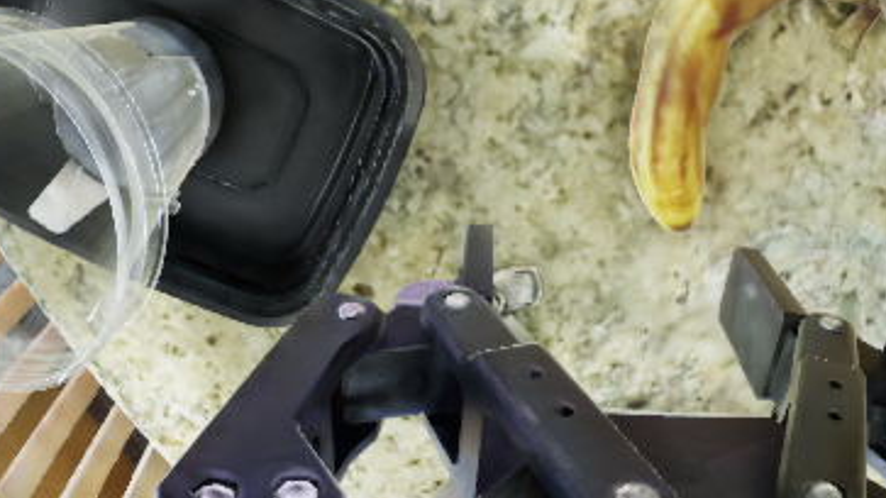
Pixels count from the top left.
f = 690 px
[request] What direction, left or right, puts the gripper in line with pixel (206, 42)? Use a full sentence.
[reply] For alignment with pixel (206, 42), the direction of travel is left.
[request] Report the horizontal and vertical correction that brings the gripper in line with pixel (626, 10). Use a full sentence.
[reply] The lateral and vertical move bringing the gripper in line with pixel (626, 10) is 2.8 centimeters right and 4.8 centimeters up.
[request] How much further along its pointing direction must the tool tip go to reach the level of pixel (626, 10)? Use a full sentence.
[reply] Along where the gripper points, the separation between its tips and pixel (626, 10) is 16.3 centimeters.
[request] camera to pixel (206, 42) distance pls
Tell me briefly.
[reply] The range from the camera to pixel (206, 42) is 28.2 centimeters.
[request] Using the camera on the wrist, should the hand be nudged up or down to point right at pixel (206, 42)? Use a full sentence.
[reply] In this camera frame, the fingers aim at pixel (206, 42) once they move up.
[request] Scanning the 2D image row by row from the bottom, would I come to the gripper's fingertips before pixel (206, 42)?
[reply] Yes.
